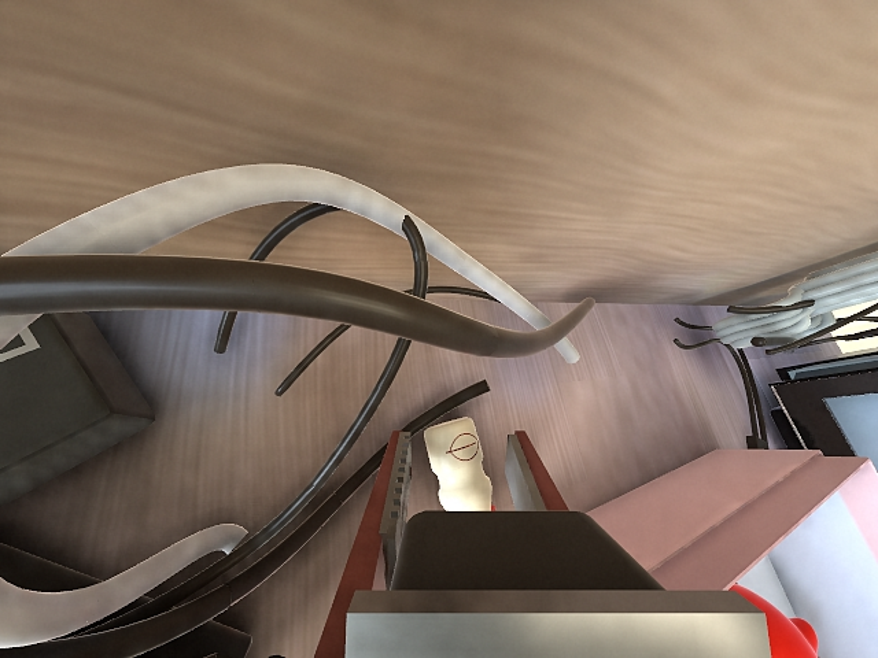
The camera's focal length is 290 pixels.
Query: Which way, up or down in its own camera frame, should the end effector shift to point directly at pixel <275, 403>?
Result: up
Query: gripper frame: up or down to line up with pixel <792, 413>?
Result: down
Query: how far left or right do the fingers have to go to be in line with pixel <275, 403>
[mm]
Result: left 75
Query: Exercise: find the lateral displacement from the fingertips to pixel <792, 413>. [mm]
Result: right 271
